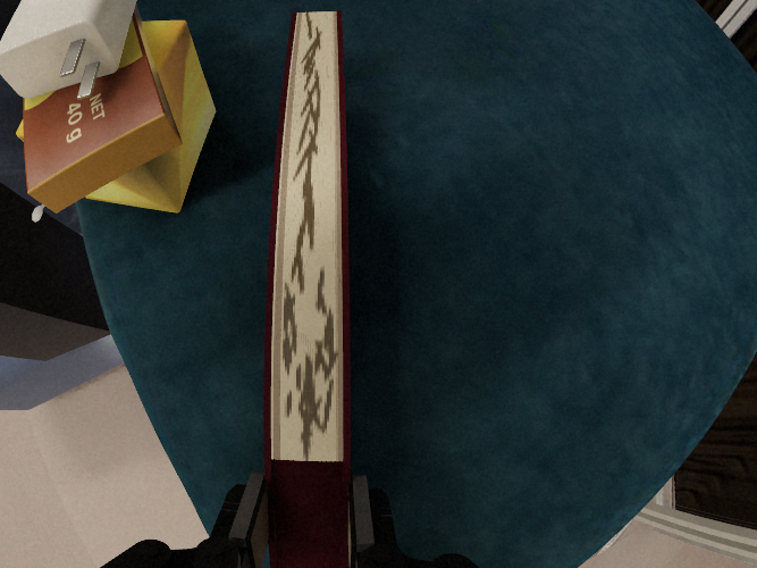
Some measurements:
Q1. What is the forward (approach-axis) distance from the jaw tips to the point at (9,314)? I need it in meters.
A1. 0.172 meters

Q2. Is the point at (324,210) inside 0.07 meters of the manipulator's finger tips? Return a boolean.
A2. False

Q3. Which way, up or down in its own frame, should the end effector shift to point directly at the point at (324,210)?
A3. Up

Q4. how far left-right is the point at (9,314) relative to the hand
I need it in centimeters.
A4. 31.2 centimeters left

